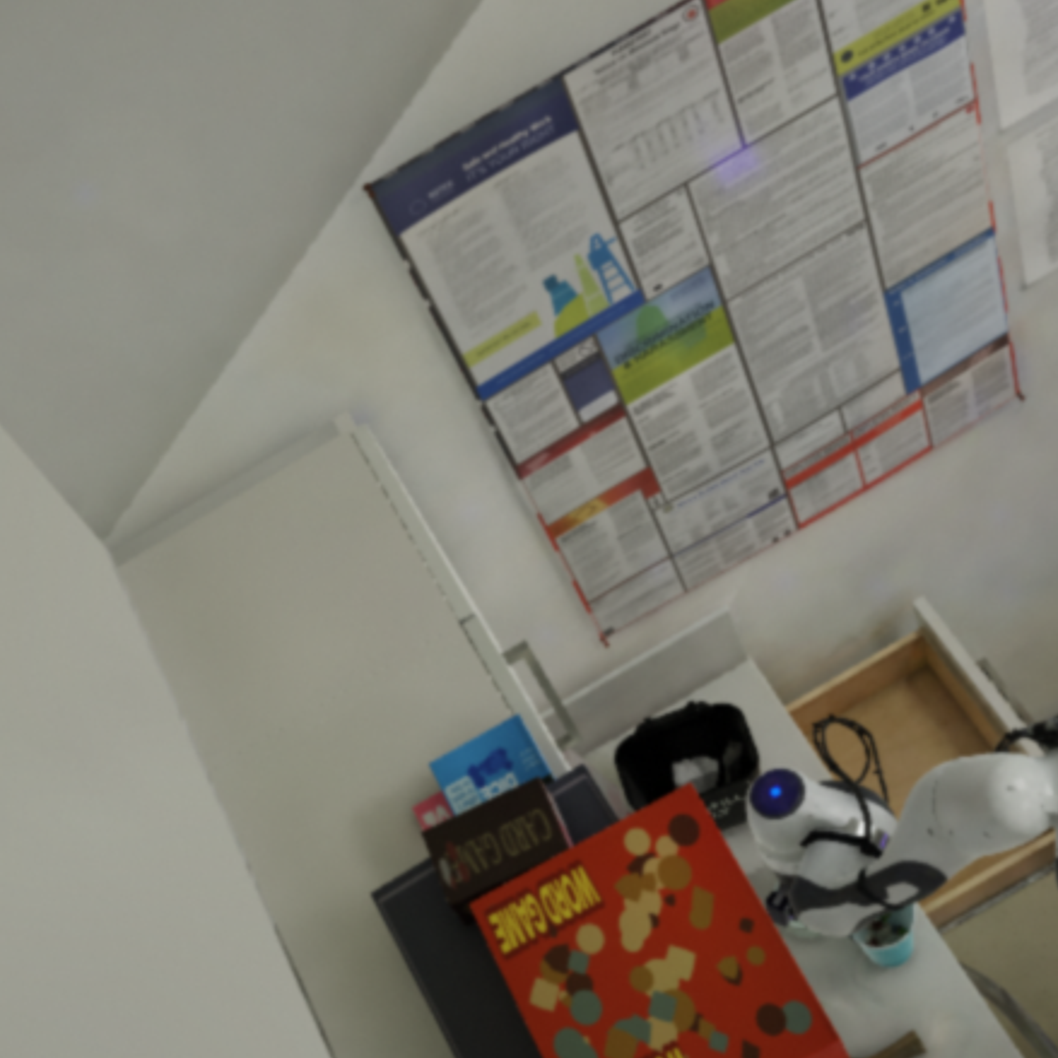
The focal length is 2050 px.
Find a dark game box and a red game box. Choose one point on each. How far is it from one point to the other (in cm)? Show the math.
Dark game box: at (492, 830), depth ~ 184.9 cm
Red game box: at (659, 936), depth ~ 174.3 cm
Gap across the image ~ 15.8 cm
Depth gap = 184.9 - 174.3 = 10.6 cm
Distance = sqrt(gap across the image**2 + depth gap**2) = sqrt(15.8**2 + 10.6**2) = 19.0 cm
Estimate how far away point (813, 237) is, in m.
2.416
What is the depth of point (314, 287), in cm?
215.7
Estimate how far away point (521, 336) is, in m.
2.337
